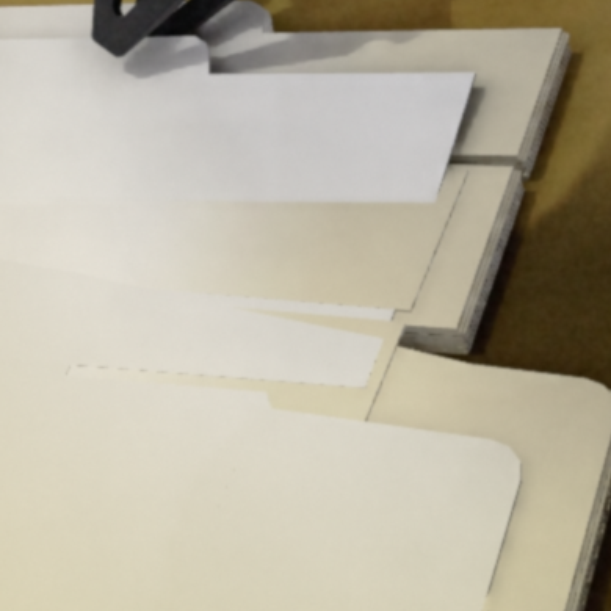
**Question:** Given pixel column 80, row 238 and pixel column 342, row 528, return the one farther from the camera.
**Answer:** pixel column 80, row 238

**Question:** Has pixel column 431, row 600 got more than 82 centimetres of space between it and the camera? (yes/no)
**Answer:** no

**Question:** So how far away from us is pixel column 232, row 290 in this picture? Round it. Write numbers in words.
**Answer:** fifty-seven centimetres

